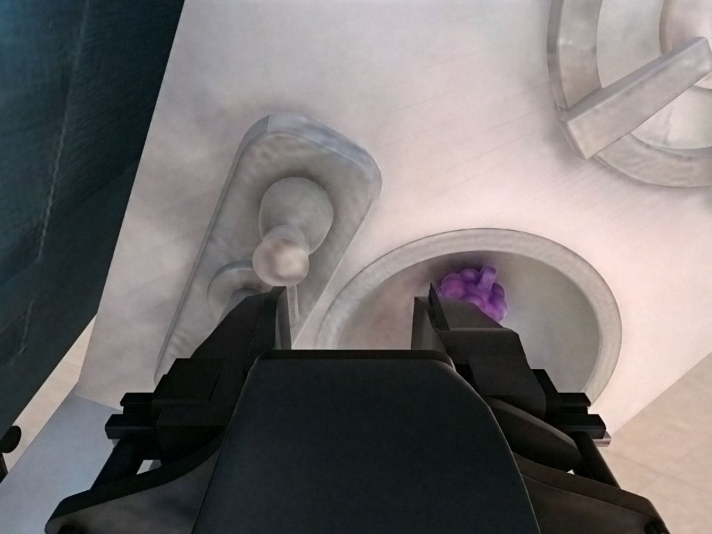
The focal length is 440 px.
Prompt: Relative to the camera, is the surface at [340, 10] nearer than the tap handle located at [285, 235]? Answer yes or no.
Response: No

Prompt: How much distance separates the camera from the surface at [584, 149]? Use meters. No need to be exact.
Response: ~0.16 meters

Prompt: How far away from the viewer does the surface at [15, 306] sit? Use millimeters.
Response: ~269 millimeters

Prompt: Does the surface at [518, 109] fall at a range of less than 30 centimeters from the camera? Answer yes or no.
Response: Yes

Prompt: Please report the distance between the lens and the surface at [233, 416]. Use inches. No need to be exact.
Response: ~2 inches

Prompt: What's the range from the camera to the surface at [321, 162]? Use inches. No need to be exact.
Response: ~7 inches

